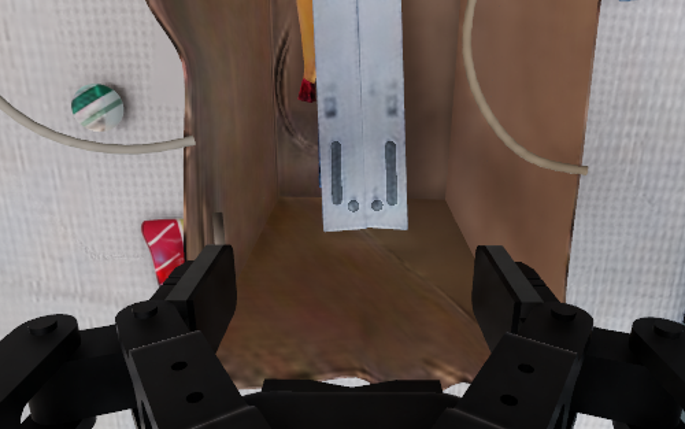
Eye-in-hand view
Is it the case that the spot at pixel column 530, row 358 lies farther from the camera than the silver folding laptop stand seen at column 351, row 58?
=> no
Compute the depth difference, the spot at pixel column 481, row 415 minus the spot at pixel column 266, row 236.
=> Just about -29 cm.
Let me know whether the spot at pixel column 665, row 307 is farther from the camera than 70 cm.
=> no
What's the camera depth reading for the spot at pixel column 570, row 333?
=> Close to 10 cm.
